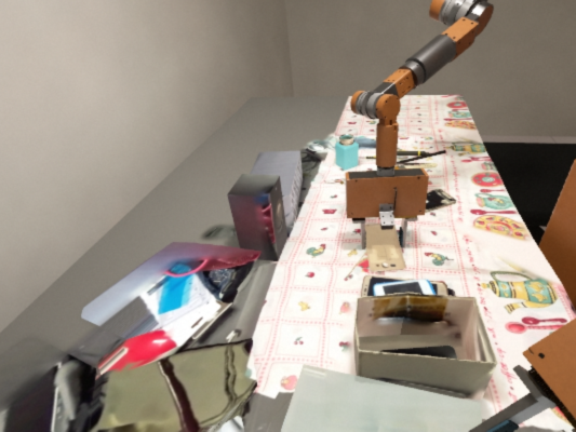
Operator: Say the depth of the open cardboard box at (x=386, y=311).
Robot: approximately 0.559m
Operator: I'm trying to figure out if the teal bottle at (x=351, y=151) or pixel (x=139, y=319) is closer to the camera. Which?
Robot: pixel (x=139, y=319)
Operator: If you measured from the camera, would pixel (x=151, y=88) or pixel (x=55, y=161) be closer?
Robot: pixel (x=55, y=161)
Operator: I'd like the distance from the camera to pixel (x=249, y=269).
Robot: approximately 0.717m
Operator: Which has the lower depth value, pixel (x=177, y=259) or pixel (x=92, y=96)?
Robot: pixel (x=177, y=259)
Operator: How far are the open cardboard box at (x=386, y=311) and the teal bottle at (x=351, y=151) from each other?
Robot: approximately 0.593m
